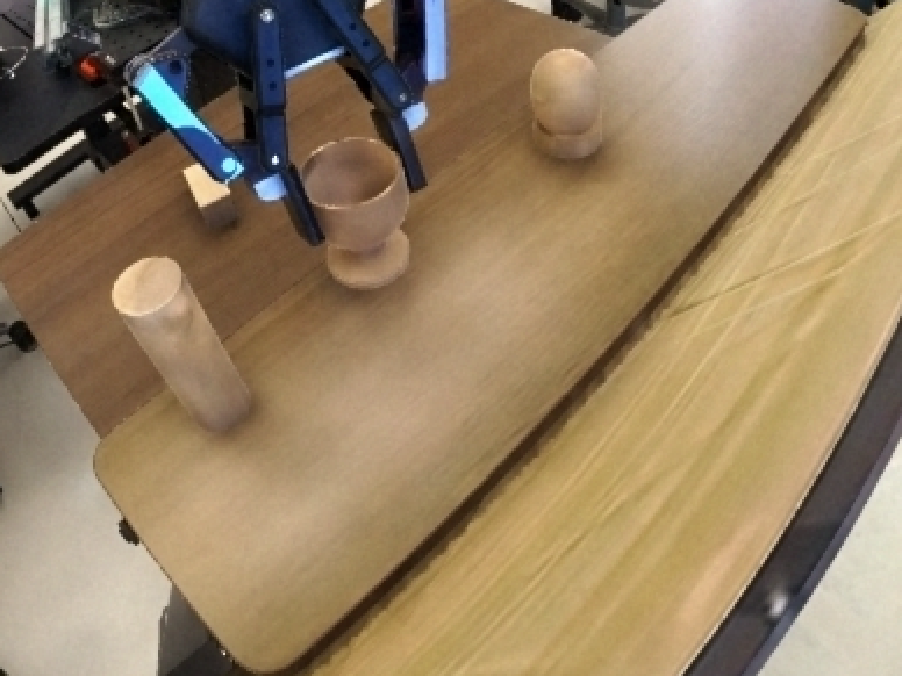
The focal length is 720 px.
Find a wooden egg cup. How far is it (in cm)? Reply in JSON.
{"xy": [368, 212], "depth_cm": 29.5}
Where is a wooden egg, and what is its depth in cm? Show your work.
Location: (566, 75)
Edges: (566, 48), (566, 134)
Size in the image = 134 - 48 = 86 px
True size: about 4.8 cm
Depth = focal length * true size / size in the image = 720 * 4.8 / 86 = 40.2 cm
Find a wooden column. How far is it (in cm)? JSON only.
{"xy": [194, 349], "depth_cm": 27.1}
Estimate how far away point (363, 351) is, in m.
0.335
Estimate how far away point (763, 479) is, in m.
0.166
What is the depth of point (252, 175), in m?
0.281
